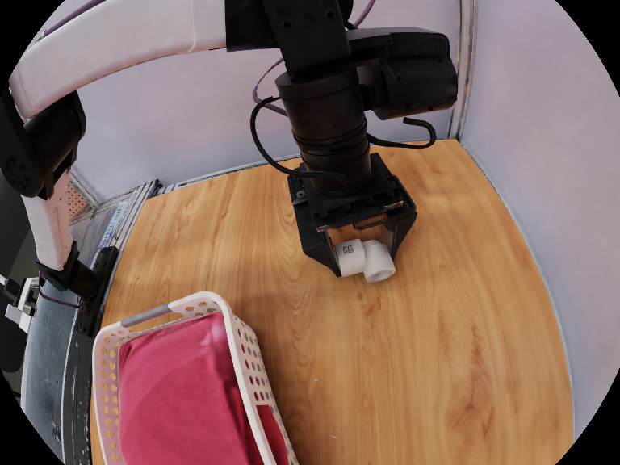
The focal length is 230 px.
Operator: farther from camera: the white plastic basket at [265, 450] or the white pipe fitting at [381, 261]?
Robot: white pipe fitting
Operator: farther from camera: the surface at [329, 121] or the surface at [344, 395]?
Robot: surface at [344, 395]
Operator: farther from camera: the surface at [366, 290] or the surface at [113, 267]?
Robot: surface at [113, 267]
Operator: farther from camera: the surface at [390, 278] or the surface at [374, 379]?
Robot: surface at [390, 278]
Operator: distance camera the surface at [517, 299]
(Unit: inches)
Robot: 7.7
